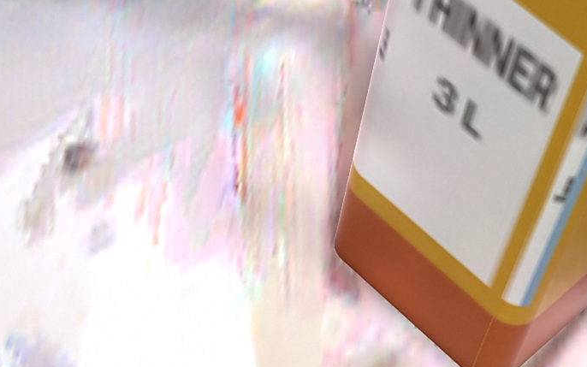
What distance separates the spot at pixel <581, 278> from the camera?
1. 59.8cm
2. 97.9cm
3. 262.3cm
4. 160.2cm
1
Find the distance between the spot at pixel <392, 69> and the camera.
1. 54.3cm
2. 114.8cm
1
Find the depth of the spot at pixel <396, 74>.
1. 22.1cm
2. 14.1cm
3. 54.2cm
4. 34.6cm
3
